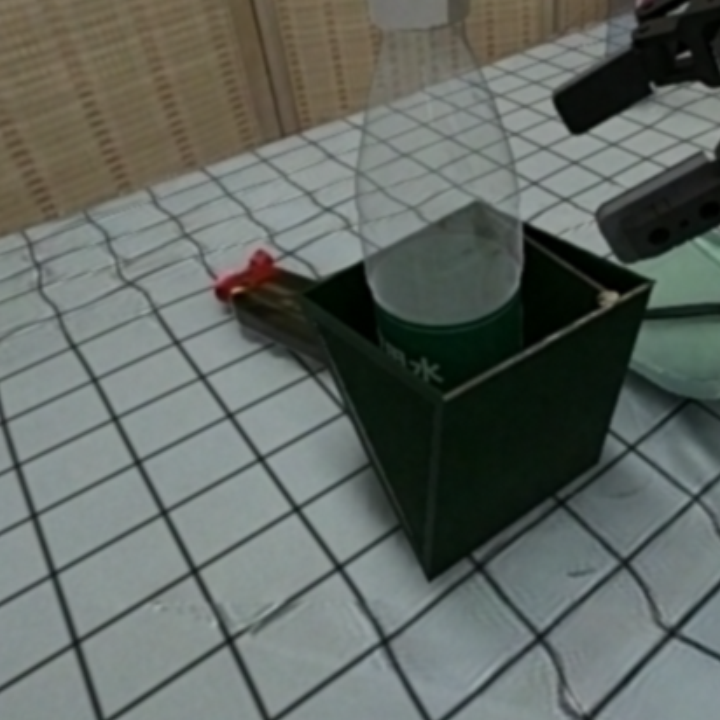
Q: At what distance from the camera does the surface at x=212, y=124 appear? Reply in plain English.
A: Estimated at 82.2 centimetres.
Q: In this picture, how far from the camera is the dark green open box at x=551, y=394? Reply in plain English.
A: Roughly 26.1 centimetres.
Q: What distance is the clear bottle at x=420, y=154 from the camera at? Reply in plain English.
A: The camera is 20.8 centimetres from the clear bottle at x=420, y=154.
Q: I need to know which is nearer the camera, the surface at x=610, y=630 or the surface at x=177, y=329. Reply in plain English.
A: Pretty sure it's the surface at x=610, y=630.
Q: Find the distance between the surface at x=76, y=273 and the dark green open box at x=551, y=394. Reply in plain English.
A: About 38.6 centimetres.
